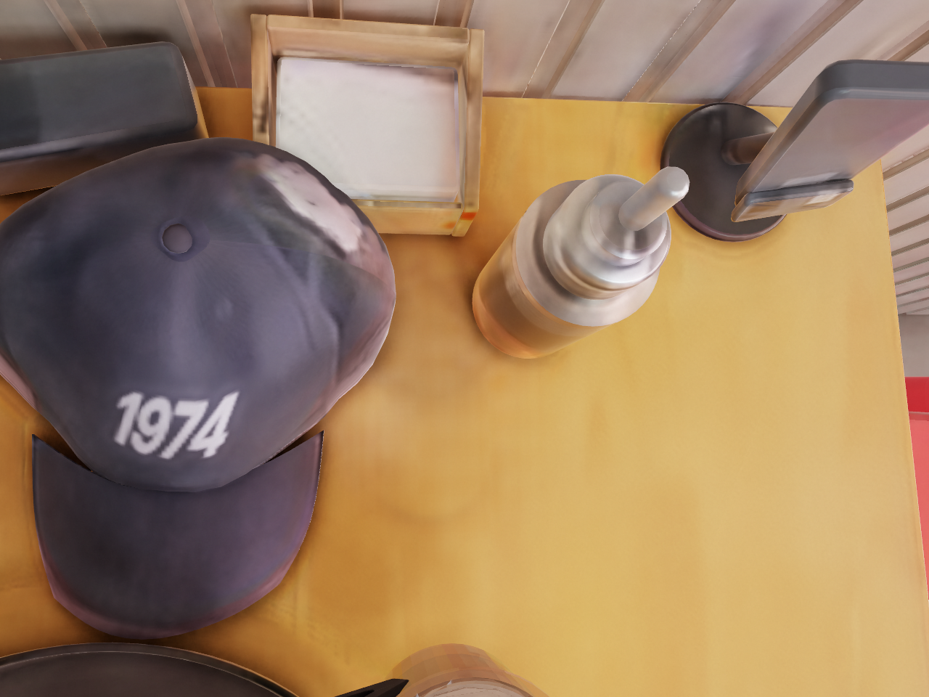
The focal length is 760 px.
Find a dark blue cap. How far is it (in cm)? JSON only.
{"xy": [207, 273], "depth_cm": 34.7}
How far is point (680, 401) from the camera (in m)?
0.469
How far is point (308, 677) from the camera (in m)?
0.415
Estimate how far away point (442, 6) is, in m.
0.403
